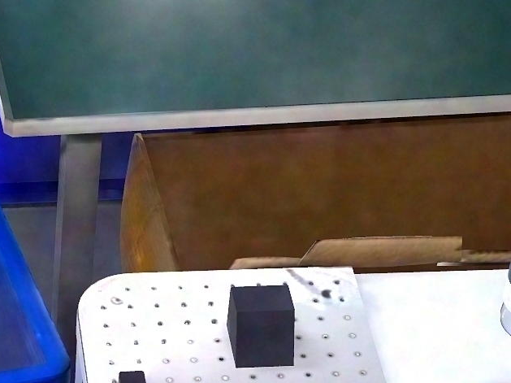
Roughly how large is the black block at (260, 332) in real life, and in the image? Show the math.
Physical size ≈ 7.3 cm
Edge pixels: (259, 285), (262, 366)
Size in pixels = √((262 - 259)² + (366 - 285)²) = 81 px
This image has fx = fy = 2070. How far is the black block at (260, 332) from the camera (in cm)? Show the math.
Distance = focal length · physical size / size in pixels = 2070 · 7.3 / 81 = 186.6 cm
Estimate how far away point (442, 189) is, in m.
2.382
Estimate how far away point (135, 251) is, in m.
2.198
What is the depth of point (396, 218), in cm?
240.1
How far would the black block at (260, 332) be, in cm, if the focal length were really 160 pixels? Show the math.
Distance = focal length · physical size / size in pixels = 160 · 7.3 / 81 = 14.4 cm
